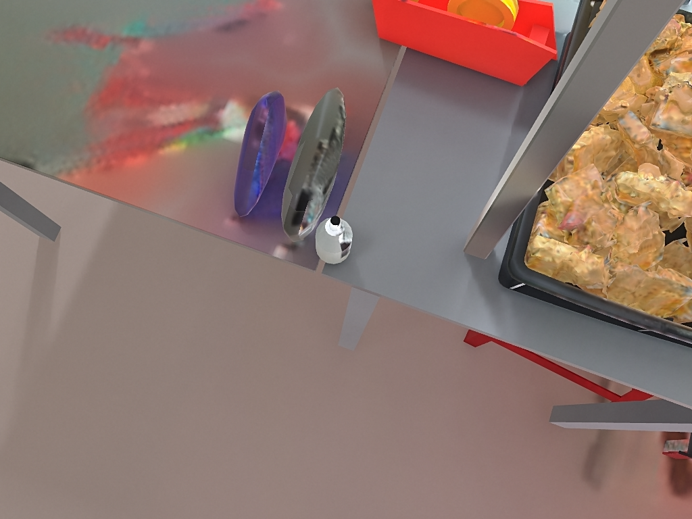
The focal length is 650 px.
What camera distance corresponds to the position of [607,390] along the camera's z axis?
1.426 m

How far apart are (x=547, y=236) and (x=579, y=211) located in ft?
0.153

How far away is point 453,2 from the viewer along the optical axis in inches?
33.57

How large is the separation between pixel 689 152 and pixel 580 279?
8.36 inches

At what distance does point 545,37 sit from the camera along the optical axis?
2.881 ft

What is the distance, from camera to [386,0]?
2.794ft

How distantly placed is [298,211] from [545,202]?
0.312 m

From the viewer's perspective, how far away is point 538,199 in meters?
0.788

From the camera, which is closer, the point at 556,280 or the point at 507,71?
the point at 556,280

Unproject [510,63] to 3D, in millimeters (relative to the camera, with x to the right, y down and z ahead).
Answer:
(224, -267, 887)

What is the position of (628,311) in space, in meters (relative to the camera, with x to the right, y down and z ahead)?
(0.328, 0.061, 0.756)

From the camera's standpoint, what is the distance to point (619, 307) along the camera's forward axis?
29.79 inches

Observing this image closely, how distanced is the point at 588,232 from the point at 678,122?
0.571ft

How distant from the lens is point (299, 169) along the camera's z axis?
770 mm

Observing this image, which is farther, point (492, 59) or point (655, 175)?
point (492, 59)

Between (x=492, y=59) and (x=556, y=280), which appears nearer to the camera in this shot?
(x=556, y=280)

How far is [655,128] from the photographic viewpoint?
78.5cm
